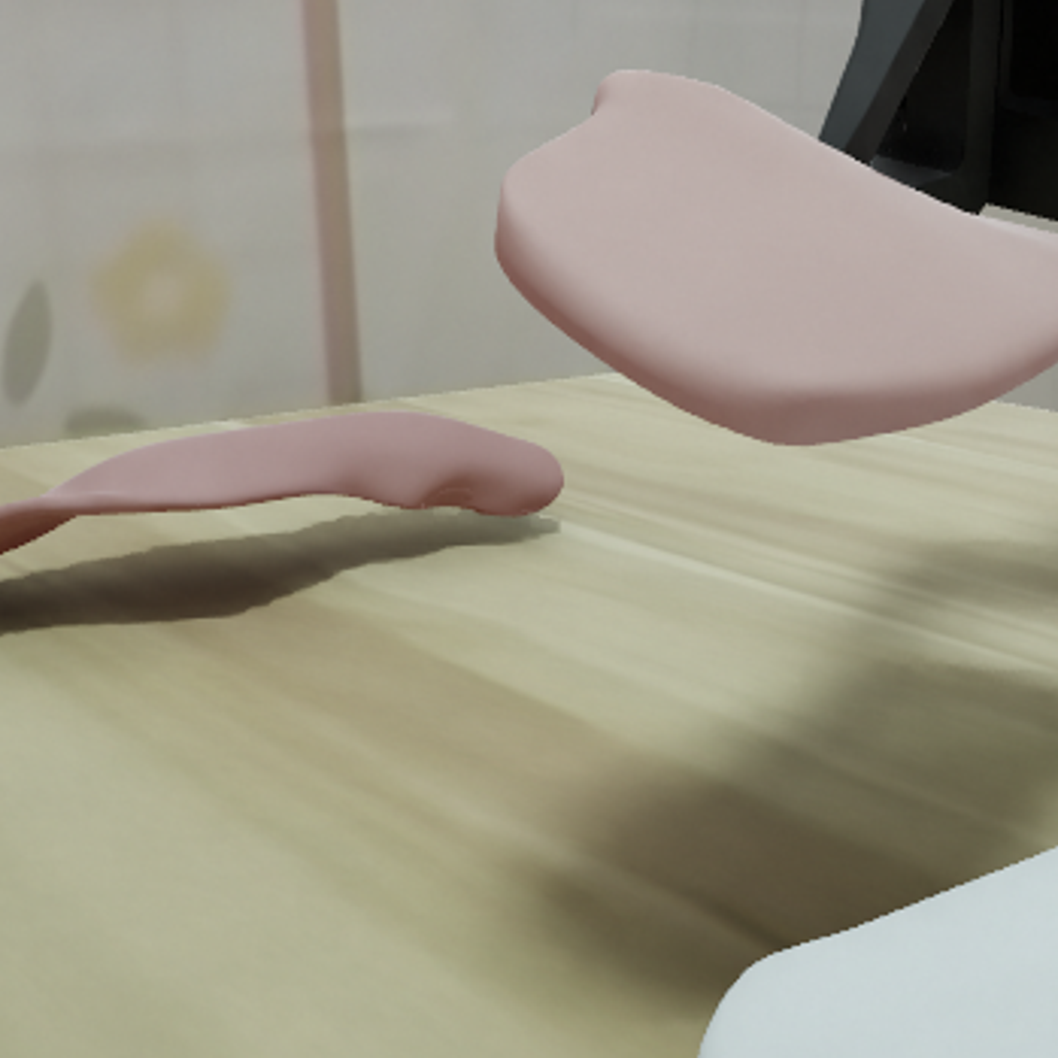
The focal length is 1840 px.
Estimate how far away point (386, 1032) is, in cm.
19.4
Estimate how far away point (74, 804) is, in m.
0.255
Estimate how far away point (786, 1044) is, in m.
0.156
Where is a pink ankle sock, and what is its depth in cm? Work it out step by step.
Location: (744, 225)
Edges: (506, 171), (1030, 381)
Apparent span = sqrt((1030 - 506)**2 + (381 - 171)**2) = 565 px
True span ~ 6.0 cm
Depth = focal length * true span / apparent span = 1840 * 6.0 / 565 = 19.5 cm
